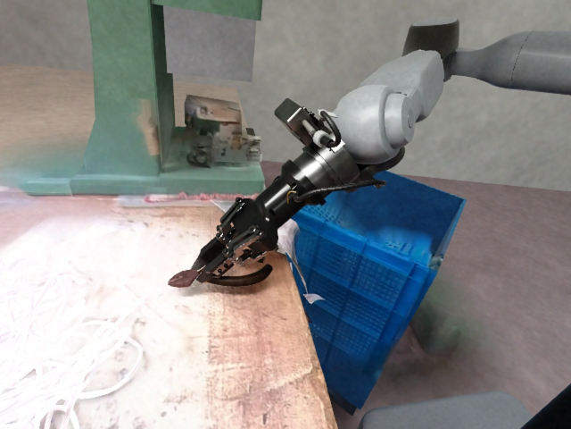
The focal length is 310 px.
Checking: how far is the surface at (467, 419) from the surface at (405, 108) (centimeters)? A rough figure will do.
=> About 90 cm.
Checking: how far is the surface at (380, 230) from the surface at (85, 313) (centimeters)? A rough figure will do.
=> About 109 cm.
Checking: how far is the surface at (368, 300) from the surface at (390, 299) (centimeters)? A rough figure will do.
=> About 6 cm.
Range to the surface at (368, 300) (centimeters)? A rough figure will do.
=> About 80 cm.
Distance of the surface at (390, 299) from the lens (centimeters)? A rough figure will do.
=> About 76 cm.
